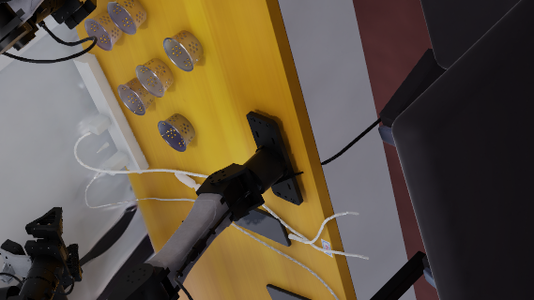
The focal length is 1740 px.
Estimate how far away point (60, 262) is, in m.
3.11
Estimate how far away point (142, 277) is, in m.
2.88
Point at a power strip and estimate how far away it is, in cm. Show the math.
Location: (108, 105)
Opposite edges: (88, 124), (120, 108)
Span in the image = √((120 − 88)² + (124 − 108)²) = 36 px
Real span ≈ 7.2 cm
Depth = focal length × real span ÷ span in the image = 1740 × 7.2 ÷ 36 = 348.0 cm
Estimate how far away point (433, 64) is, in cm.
314.2
